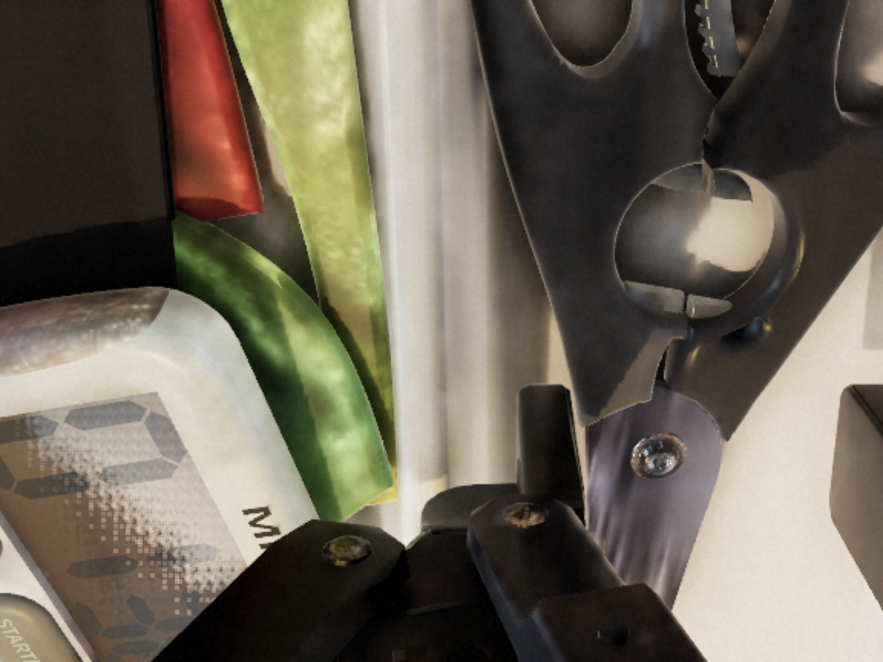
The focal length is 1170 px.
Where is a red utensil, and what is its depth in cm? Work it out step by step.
Pixel: (196, 48)
Endpoints: (167, 112), (240, 105)
Span in pixels = √((240 - 167)² + (112 - 105)²) = 73 px
True span ≈ 1.0 cm
Depth = focal length · true span / span in pixels = 1170 · 1.0 / 73 = 16.0 cm
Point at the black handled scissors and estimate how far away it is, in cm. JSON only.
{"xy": [650, 489], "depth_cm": 19.4}
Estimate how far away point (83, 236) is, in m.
0.170
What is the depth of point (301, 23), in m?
0.159
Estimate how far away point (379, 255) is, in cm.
17.7
